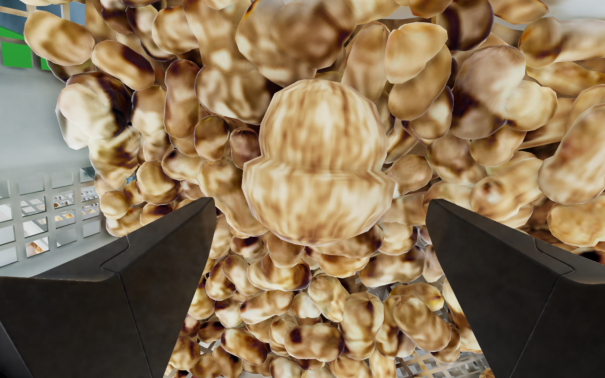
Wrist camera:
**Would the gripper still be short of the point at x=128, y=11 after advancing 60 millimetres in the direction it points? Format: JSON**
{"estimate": true}

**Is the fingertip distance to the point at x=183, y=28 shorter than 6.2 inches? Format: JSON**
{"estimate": true}

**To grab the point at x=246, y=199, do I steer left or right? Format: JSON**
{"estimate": "left"}

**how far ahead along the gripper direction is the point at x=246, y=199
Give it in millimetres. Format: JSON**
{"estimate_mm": 16}

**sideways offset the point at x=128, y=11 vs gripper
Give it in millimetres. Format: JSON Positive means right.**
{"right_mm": -98}

